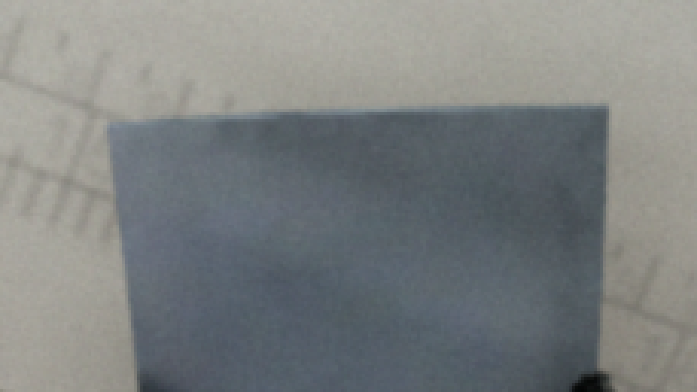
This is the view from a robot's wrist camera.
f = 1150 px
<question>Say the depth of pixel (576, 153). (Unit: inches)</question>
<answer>About 3.3 inches from the camera.</answer>
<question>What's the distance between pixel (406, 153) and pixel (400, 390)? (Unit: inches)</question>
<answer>Around 0.8 inches, point to point.</answer>
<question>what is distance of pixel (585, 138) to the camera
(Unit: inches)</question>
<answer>Roughly 3.3 inches from the viewpoint.</answer>
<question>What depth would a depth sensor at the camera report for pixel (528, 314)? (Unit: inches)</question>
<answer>Roughly 3.6 inches.</answer>
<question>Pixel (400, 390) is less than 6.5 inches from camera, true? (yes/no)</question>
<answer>Yes</answer>
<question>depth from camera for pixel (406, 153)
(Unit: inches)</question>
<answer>Roughly 3.3 inches from the viewpoint.</answer>
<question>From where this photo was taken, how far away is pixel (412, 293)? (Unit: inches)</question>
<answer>Roughly 3.5 inches from the viewpoint.</answer>
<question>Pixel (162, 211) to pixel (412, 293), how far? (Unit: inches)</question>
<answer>0.8 inches</answer>
